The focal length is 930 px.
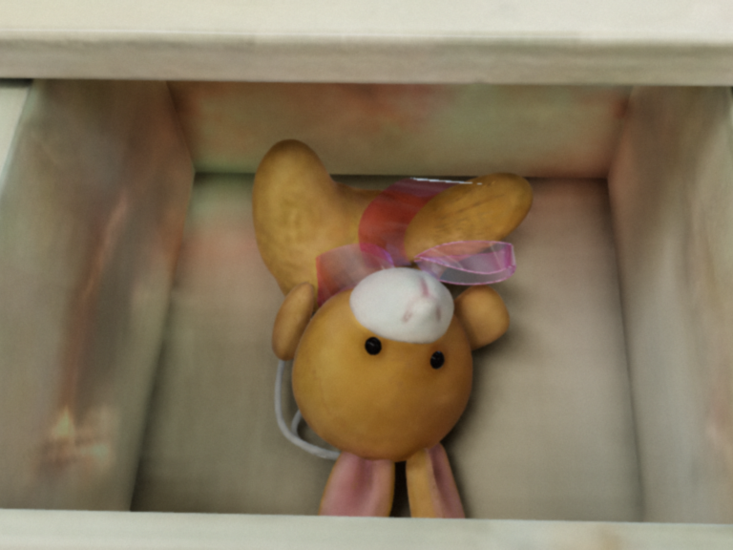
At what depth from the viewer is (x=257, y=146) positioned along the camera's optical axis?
22.4cm

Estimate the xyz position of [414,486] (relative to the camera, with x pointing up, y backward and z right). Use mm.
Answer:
(-40, -175, 9)

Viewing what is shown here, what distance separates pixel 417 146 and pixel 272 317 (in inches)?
2.09

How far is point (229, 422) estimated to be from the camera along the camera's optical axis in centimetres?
19.7

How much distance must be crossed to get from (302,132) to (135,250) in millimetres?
52

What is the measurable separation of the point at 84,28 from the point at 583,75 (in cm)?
6.8

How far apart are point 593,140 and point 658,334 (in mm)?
60

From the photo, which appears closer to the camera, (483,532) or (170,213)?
(483,532)

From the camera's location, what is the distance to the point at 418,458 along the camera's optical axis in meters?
0.18

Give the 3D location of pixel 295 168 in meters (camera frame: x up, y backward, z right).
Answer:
(0.020, -0.175, -0.013)

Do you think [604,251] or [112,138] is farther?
[604,251]

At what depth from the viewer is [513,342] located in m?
0.20

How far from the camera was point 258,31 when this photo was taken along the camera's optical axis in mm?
125

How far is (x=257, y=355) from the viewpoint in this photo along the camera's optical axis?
8.08 inches

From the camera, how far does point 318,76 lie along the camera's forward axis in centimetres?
13.0

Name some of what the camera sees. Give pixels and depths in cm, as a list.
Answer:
- orange toy (352,241): 18.6 cm

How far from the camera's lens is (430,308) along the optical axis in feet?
0.56

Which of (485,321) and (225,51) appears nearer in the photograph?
(225,51)
